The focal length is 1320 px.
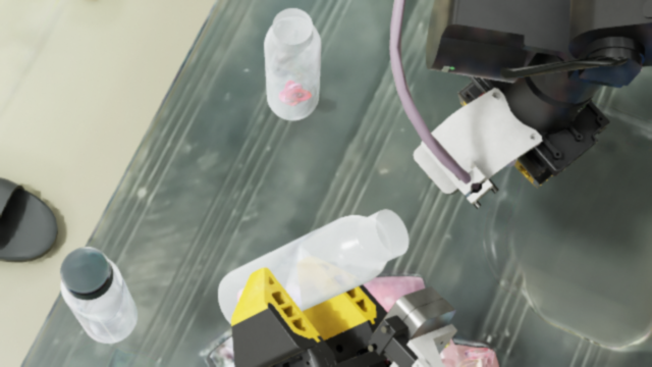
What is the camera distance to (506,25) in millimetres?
833

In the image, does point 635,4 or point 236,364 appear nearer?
point 635,4

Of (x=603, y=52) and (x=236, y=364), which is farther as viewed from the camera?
(x=236, y=364)

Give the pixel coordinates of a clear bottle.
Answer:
(351, 254)

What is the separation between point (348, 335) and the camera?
89.9 centimetres

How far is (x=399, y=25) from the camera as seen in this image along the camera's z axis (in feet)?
2.797

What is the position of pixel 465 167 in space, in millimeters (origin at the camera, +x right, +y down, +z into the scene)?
(99, -11, 938)

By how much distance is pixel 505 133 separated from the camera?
0.940 meters

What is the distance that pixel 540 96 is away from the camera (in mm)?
907

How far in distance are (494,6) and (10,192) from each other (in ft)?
2.691

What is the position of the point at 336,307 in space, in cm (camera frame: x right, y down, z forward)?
(0.7, 8.5, 90.1)

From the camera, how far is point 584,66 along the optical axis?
0.794 m

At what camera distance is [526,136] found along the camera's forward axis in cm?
94.1

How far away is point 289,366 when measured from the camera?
850 mm

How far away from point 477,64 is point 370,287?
27.5cm

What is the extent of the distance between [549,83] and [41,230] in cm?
80.6

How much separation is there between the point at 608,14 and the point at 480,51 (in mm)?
99
